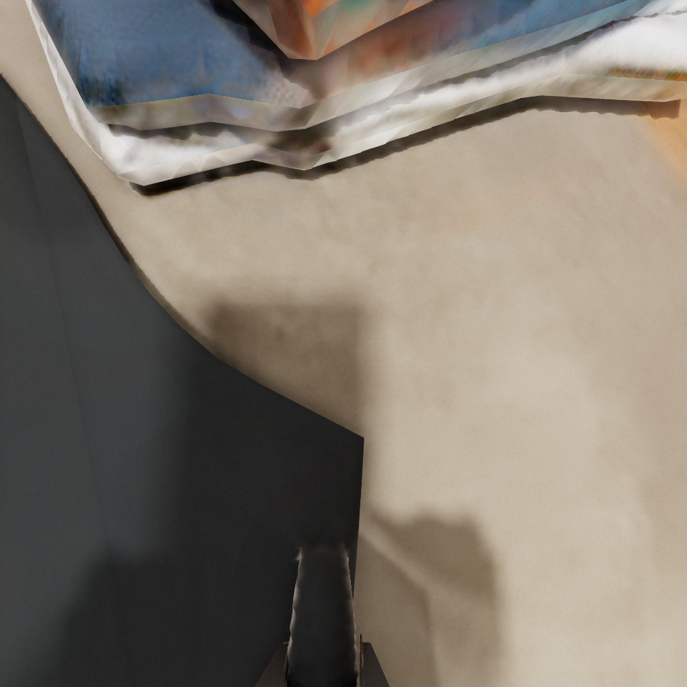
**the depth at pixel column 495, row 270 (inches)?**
Maybe 5.9 in.

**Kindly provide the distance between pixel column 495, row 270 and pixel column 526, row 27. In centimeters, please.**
Around 6.3 cm, point to point.

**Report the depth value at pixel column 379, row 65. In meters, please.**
I'd say 0.106 m.

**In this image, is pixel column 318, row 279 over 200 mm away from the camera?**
Nope.

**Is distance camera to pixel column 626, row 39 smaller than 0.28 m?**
Yep.

